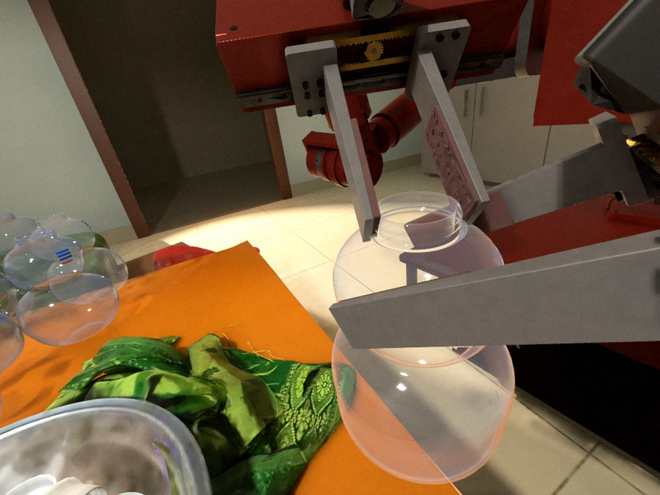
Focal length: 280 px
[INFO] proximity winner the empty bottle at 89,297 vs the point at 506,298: point at 506,298
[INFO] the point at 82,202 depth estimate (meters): 1.519
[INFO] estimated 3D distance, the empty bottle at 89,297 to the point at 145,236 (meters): 1.565
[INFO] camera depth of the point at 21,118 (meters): 1.317
